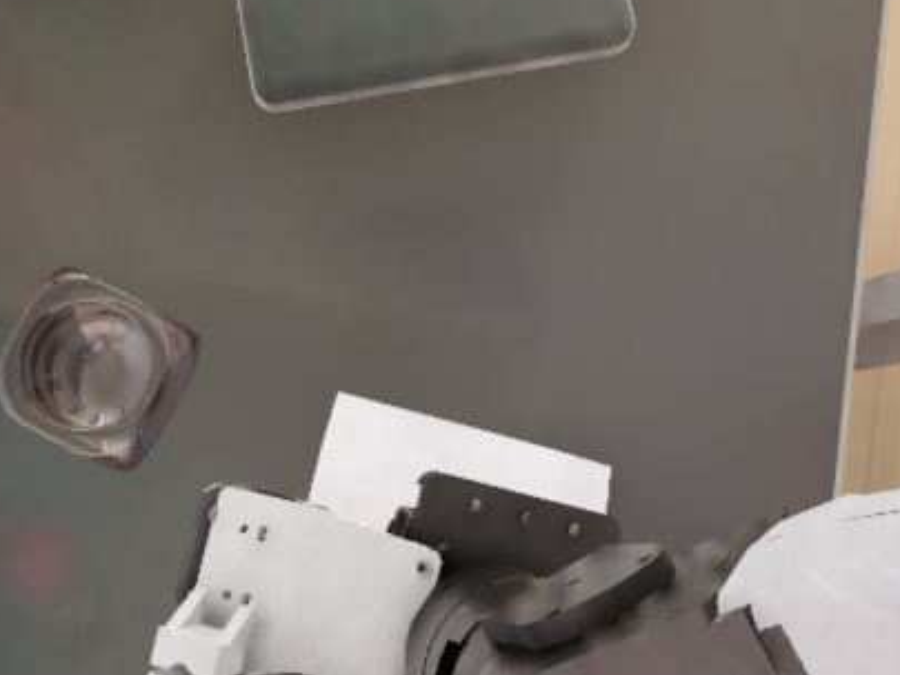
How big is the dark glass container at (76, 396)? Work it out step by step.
Actual size ≈ 6.8 cm
Edge pixels: (15, 328), (173, 411)
Size in pixels = √((173 − 15)² + (411 − 328)²) = 178 px
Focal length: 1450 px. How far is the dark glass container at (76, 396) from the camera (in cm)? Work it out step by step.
Distance = focal length × actual size ÷ size in pixels = 1450 × 6.8 ÷ 178 = 55.4 cm
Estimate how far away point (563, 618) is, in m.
0.281
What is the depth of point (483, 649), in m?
0.370
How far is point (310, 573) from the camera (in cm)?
42.7
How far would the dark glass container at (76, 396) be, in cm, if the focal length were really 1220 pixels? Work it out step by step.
Distance = focal length × actual size ÷ size in pixels = 1220 × 6.8 ÷ 178 = 46.6 cm
